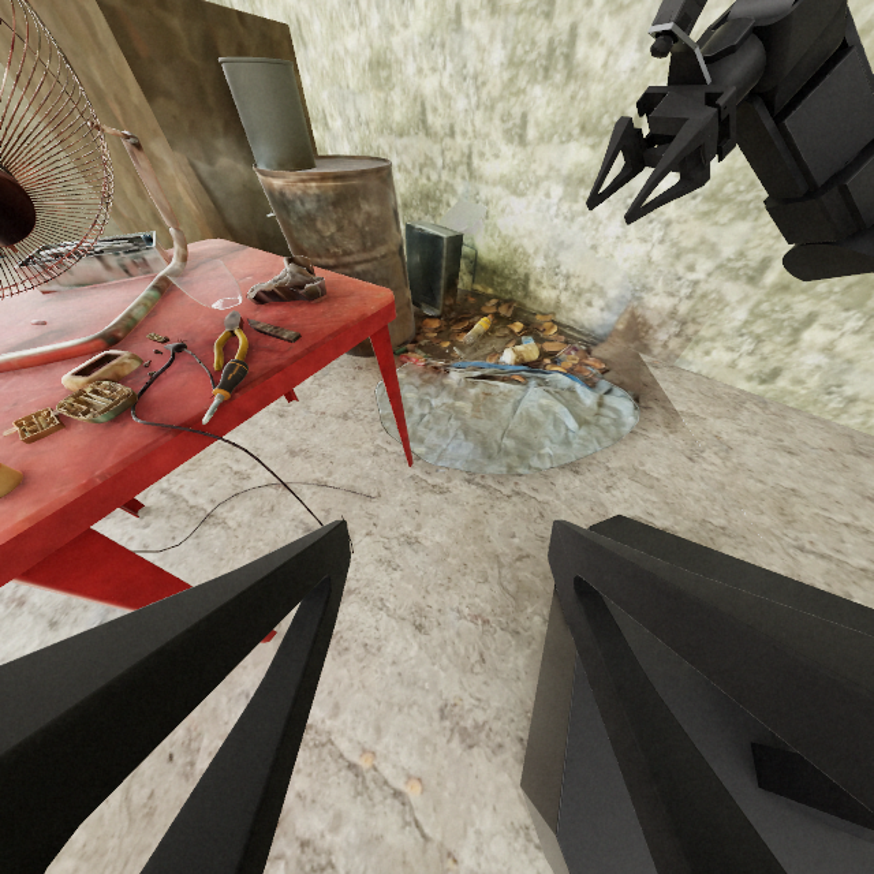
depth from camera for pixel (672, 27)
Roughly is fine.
Depth: 23 cm.
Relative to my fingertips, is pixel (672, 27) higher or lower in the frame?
Pixel (672, 27) is higher in the frame.
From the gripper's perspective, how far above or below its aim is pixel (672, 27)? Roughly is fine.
Moving 30 cm up aligns it.
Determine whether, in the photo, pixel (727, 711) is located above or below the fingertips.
Pixel (727, 711) appears below the fingertips in the photo.
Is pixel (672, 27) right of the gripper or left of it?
Right, no doubt.
